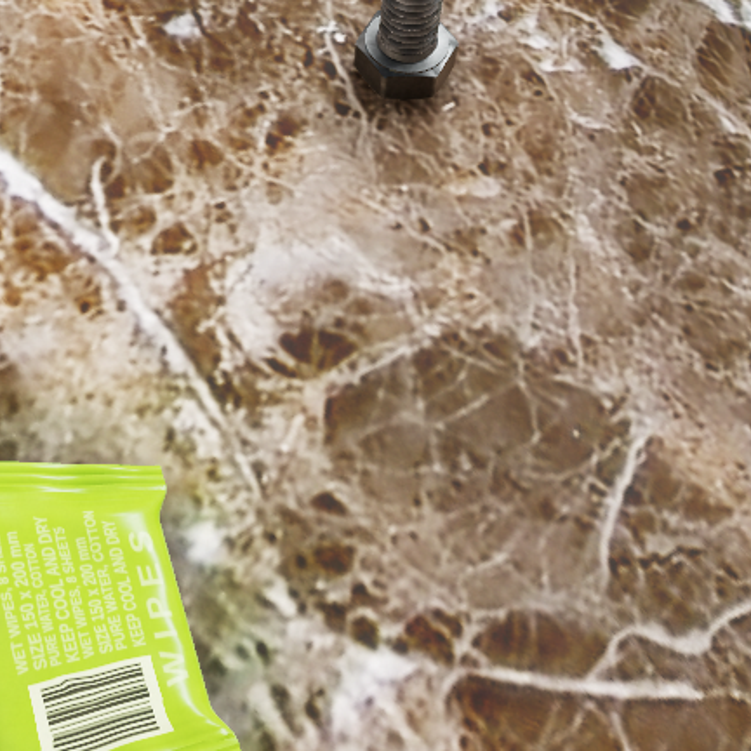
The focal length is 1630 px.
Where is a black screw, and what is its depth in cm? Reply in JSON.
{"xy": [416, 65], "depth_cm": 38.0}
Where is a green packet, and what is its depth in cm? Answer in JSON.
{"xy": [53, 564], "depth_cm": 30.9}
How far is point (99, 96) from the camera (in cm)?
38.5
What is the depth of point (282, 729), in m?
0.305
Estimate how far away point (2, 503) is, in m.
0.316
